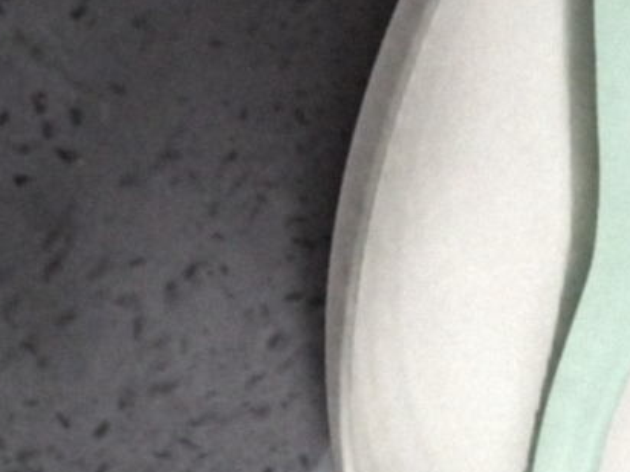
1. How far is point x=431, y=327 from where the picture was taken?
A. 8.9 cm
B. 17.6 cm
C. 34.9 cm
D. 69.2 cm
B
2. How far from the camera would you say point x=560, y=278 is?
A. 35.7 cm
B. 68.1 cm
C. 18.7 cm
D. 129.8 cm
C
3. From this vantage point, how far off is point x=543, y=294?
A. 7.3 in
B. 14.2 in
A
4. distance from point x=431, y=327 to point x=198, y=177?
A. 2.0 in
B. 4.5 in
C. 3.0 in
A
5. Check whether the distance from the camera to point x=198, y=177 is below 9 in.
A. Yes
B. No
A
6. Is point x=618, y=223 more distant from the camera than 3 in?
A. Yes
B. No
A
